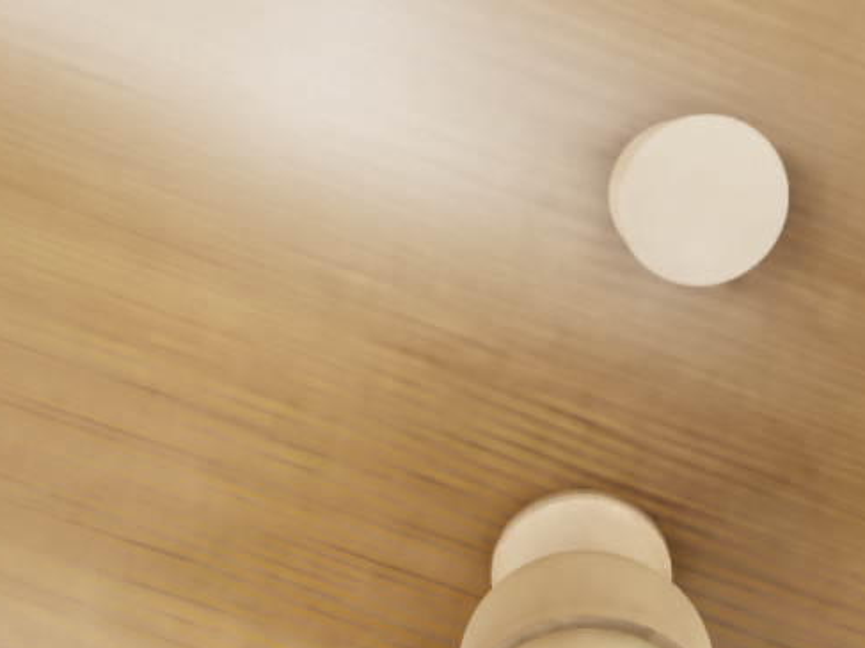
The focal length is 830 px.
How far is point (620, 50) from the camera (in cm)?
16.3
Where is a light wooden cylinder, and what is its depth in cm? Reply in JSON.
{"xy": [674, 181], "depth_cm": 14.1}
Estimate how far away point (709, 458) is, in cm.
18.7
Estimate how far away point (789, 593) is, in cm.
19.5
